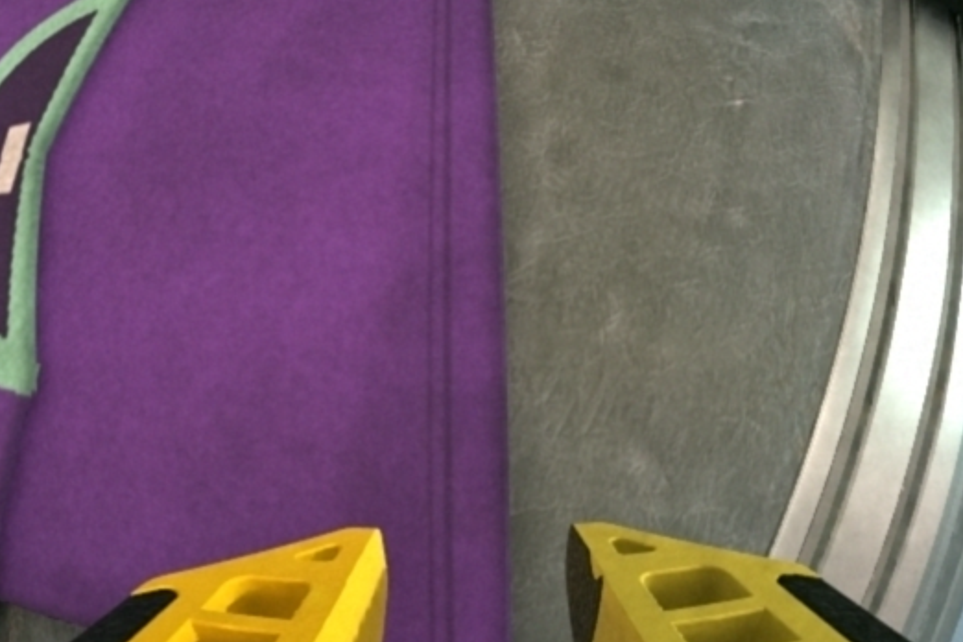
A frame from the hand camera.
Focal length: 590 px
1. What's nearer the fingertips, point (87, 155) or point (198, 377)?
Point (198, 377)
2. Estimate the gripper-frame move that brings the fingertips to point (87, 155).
12.8 cm left; 5.6 cm up; 10.2 cm forward
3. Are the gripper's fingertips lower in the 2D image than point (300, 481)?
Yes
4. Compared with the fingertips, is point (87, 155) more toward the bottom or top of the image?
Top
